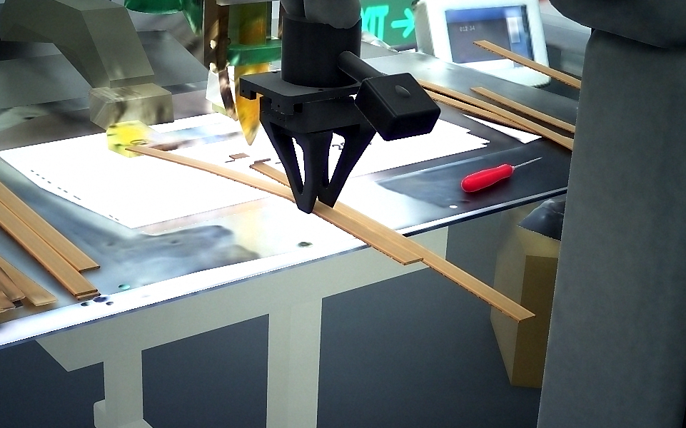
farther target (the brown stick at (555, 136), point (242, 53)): the brown stick at (555, 136)
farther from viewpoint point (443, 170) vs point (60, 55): point (60, 55)
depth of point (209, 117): 1.22 m
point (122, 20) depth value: 1.22 m
